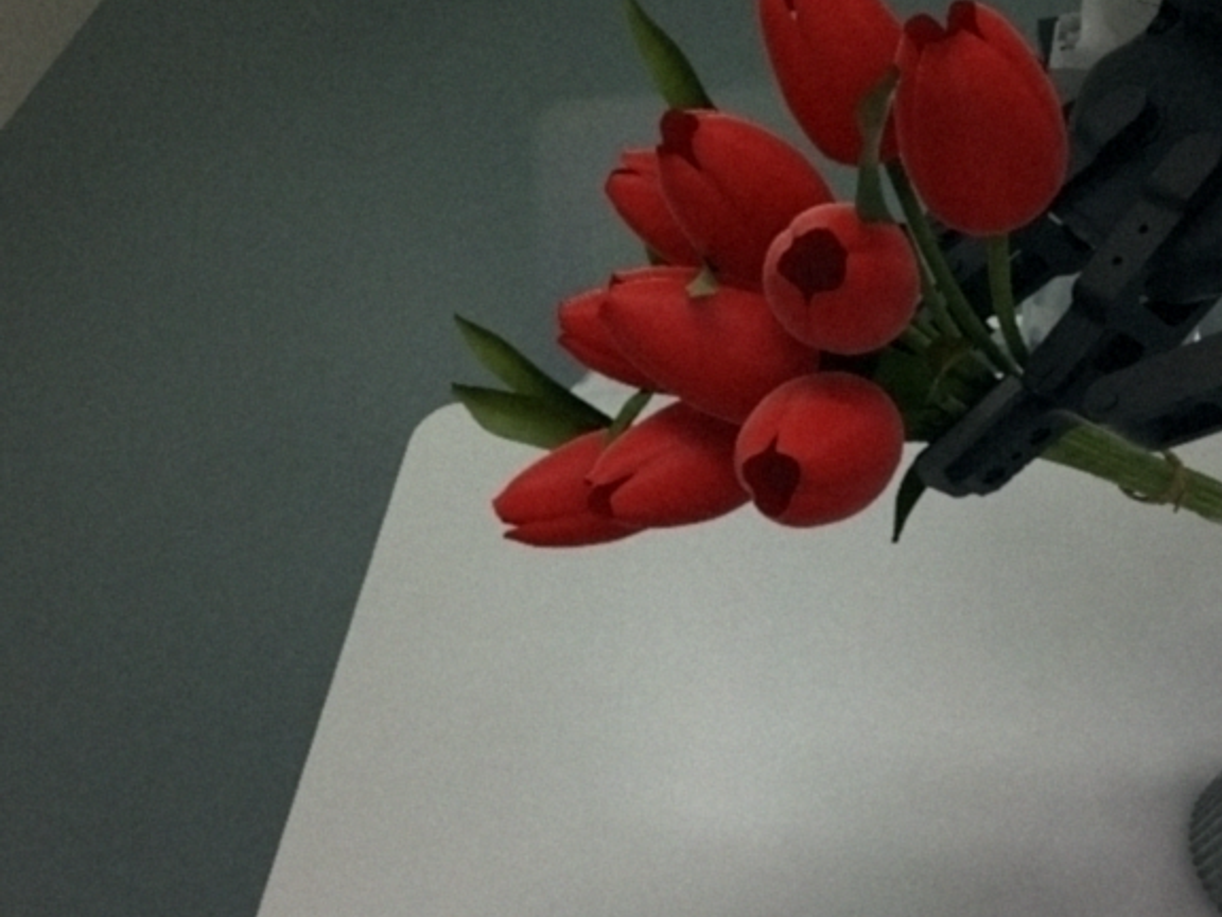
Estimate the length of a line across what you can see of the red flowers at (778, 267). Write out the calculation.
Actual span ≈ 13.1 cm
Opposite edges: (637, 534), (913, 15)
Span in pixels = √((913 − 637)² + (534 − 15)²) = 588 px
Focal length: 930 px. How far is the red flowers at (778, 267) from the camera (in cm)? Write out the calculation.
Depth = focal length × actual span / span in pixels = 930 × 13.1 / 588 = 20.7 cm
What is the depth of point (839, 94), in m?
0.206
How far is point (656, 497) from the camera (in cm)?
22.6
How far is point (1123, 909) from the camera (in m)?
0.507
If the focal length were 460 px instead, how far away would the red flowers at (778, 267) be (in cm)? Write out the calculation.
Depth = focal length × actual span / span in pixels = 460 × 13.1 / 588 = 10.2 cm
